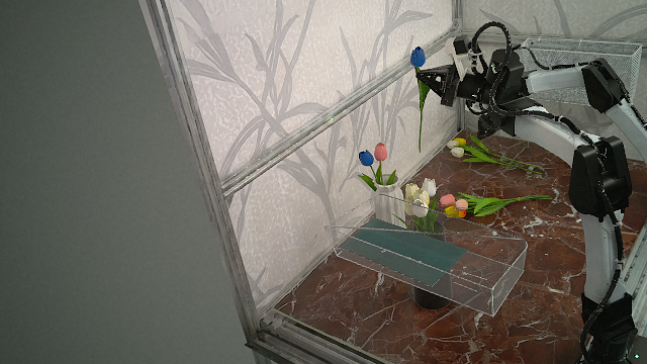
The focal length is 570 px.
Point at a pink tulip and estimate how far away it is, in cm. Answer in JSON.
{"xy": [381, 151], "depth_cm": 145.8}
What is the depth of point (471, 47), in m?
1.211
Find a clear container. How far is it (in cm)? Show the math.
Position in the image: (474, 275)
Edge pixels: (344, 214), (516, 281)
Apparent size = √((516 - 344)² + (281 - 214)²) = 185 px
Actual size ≈ 34.1 cm
Depth = focal length · actual size / apparent size = 570 · 34.1 / 185 = 105.1 cm
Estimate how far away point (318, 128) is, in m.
1.505
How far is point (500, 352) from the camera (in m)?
1.262
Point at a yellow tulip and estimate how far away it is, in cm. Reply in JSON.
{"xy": [460, 142], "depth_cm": 205.9}
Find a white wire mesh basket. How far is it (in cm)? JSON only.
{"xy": [636, 69], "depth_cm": 169.6}
